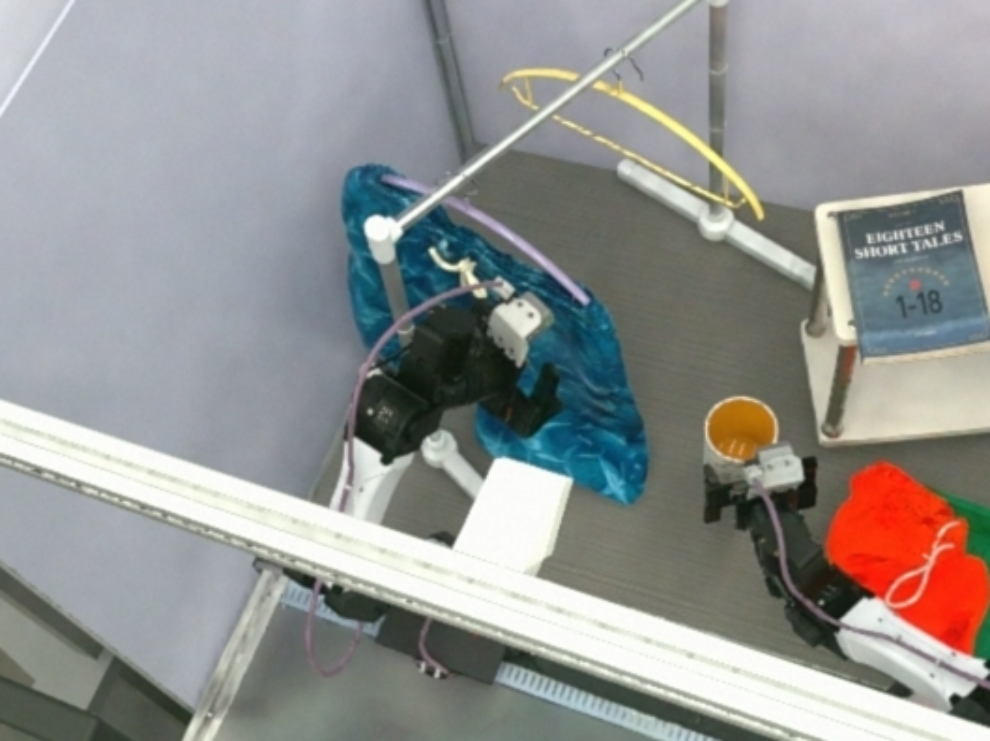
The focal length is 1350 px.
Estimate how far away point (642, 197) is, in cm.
218.1
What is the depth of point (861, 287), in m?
1.62
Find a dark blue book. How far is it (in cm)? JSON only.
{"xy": [917, 279], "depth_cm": 161.0}
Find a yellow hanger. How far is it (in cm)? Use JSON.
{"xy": [682, 131], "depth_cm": 165.6}
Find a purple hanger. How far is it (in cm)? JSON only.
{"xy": [562, 277], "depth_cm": 163.6}
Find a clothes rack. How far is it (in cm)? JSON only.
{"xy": [723, 225], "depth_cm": 209.7}
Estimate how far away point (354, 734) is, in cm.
187.5
